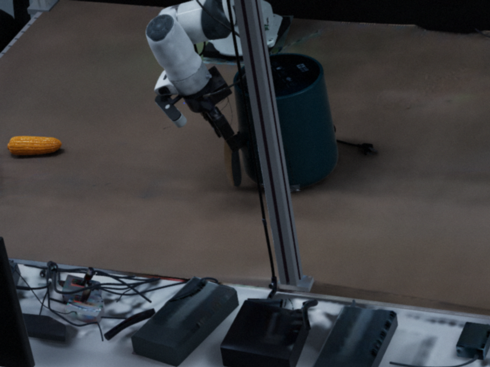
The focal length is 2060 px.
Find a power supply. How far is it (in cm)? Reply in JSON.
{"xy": [358, 350], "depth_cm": 423.3}
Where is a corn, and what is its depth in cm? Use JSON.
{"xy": [26, 149], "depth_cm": 509.9}
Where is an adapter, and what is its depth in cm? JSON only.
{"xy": [483, 334], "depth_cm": 424.4}
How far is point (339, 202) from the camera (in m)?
4.765
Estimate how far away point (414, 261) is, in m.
4.533
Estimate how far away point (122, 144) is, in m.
5.108
